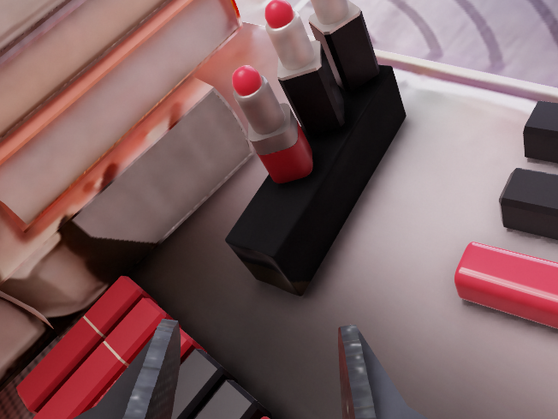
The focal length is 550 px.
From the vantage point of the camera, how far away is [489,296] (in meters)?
0.210

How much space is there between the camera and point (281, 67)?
0.247 m

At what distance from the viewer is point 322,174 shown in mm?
253

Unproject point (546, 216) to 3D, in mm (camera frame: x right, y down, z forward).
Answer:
(107, 3, 217)

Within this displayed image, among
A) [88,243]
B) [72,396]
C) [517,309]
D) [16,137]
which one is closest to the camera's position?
[517,309]

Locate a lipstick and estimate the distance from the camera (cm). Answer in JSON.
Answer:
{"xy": [314, 80], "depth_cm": 24.2}

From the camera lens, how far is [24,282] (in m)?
0.277

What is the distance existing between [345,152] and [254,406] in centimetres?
12.3

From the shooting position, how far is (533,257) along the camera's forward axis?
207 millimetres

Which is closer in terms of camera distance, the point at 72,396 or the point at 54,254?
the point at 72,396

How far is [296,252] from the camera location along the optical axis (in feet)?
0.808

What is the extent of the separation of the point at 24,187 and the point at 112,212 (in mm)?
45

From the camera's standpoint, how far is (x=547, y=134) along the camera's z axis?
0.239 m

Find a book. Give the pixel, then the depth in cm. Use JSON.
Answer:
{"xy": [91, 218], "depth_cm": 28.6}

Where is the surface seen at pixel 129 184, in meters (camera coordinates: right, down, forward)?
(-0.080, -0.013, 0.292)

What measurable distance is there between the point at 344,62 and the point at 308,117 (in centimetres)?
3.3

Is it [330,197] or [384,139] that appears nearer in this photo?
[330,197]

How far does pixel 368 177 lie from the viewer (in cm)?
28.6
